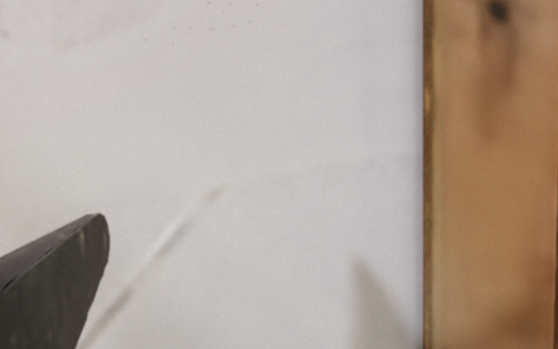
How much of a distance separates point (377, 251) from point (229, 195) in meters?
0.049

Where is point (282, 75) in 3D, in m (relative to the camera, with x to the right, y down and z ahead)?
(0.001, -0.030, 0.250)

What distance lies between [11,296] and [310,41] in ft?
0.544

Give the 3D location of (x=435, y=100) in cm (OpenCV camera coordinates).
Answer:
(4.0, -1.9, 21.3)

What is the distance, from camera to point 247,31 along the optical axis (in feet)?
0.823

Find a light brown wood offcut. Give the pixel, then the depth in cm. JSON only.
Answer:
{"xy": [480, 182], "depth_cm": 21.3}

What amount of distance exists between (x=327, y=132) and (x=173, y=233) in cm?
6.0

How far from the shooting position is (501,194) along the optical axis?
21.2 cm

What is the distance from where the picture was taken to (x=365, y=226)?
0.826ft

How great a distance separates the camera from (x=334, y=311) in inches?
10.19

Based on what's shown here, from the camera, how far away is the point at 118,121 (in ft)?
0.873

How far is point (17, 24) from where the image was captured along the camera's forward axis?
269mm

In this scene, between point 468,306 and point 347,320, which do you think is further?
point 347,320

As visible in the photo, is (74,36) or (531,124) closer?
(531,124)

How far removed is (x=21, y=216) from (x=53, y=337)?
18.4cm

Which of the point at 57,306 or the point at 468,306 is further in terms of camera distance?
the point at 468,306

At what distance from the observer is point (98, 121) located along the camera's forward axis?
268mm

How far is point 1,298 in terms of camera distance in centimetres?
9.2
